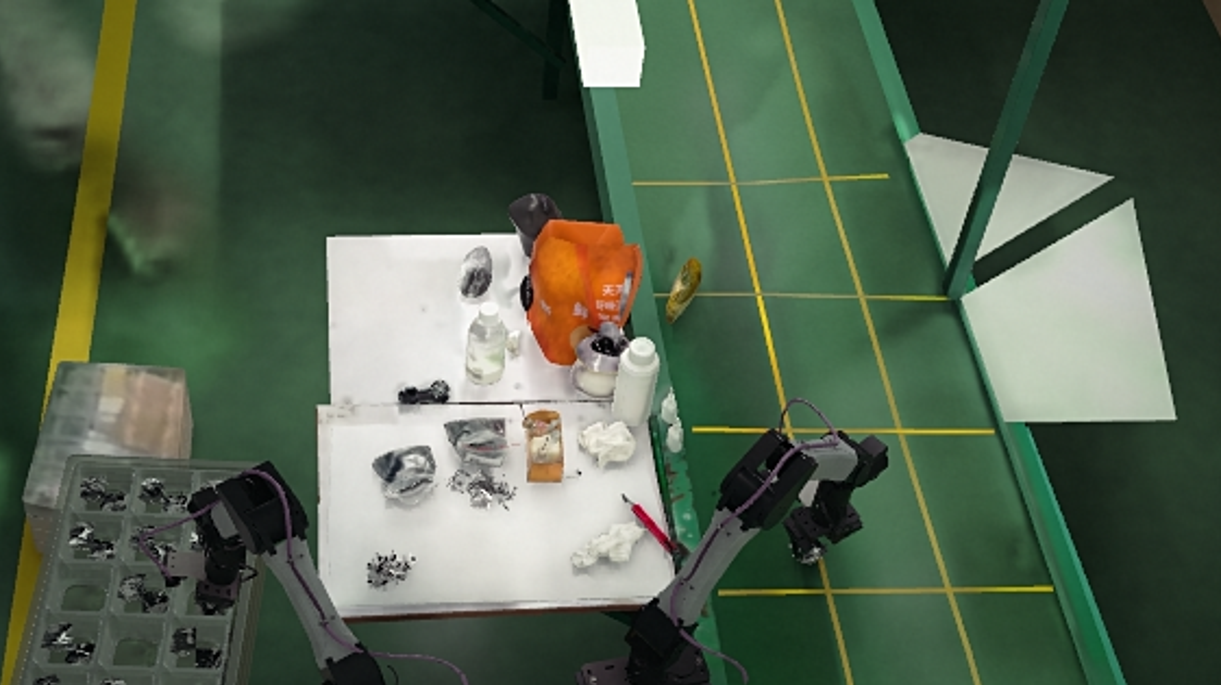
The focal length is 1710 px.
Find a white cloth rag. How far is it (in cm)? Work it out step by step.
Pixel: (614, 546)
Endpoints: (584, 567), (640, 528)
Size in pixels = √((640 - 584)² + (567 - 528)²) = 68 px
Actual size ≈ 12.2 cm
Distance = focal length × actual size / size in pixels = 1710 × 12.2 / 68 = 306.8 cm
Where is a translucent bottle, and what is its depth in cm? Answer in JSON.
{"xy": [484, 342], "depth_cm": 304.4}
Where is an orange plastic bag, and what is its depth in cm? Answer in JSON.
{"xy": [603, 270], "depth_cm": 307.9}
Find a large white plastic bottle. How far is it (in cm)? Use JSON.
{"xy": [638, 407], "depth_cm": 304.2}
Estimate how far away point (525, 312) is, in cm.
324.0
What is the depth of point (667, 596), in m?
2.62
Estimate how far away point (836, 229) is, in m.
3.46
